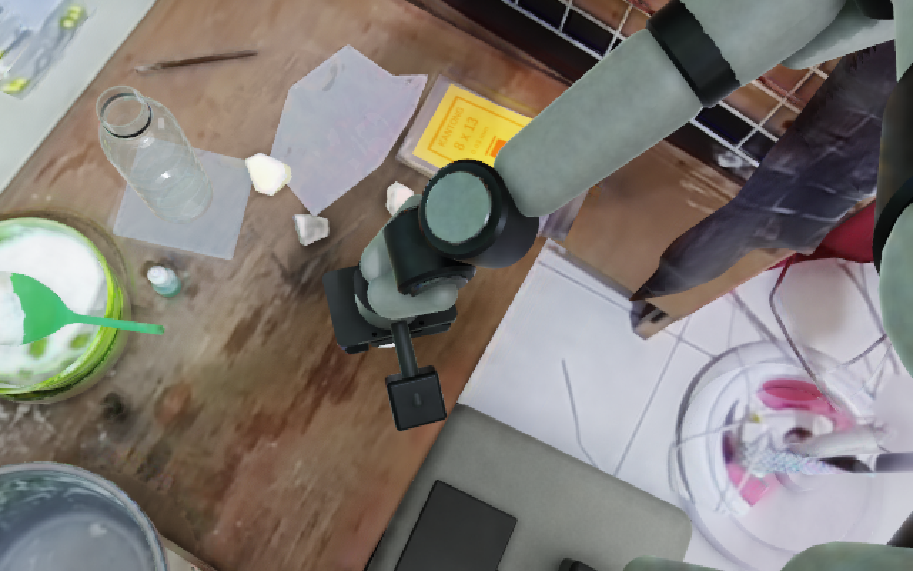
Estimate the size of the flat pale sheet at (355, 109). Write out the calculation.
Actual span: about 15.4 cm
Edges: (286, 164), (400, 75)
Span in pixels = sqrt((400 - 286)^2 + (164 - 75)^2) = 145 px
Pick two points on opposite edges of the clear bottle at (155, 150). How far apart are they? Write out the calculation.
Actual span: about 6.5 cm
Edges: (124, 177), (182, 128)
Span in pixels = sqrt((182 - 124)^2 + (177 - 128)^2) = 76 px
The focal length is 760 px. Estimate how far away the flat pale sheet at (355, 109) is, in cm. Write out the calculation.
Depth = focal length * actual span / span in pixels = 760 * 15.4 / 145 = 80.7 cm
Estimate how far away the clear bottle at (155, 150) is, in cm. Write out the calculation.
Depth = focal length * actual span / span in pixels = 760 * 6.5 / 76 = 65.0 cm
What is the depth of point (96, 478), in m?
0.552
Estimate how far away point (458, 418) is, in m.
1.294
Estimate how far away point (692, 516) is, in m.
1.446
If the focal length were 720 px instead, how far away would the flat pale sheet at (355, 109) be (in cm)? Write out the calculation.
Depth = focal length * actual span / span in pixels = 720 * 15.4 / 145 = 76.5 cm
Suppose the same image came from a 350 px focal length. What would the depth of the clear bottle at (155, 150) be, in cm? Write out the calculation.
Depth = focal length * actual span / span in pixels = 350 * 6.5 / 76 = 29.9 cm
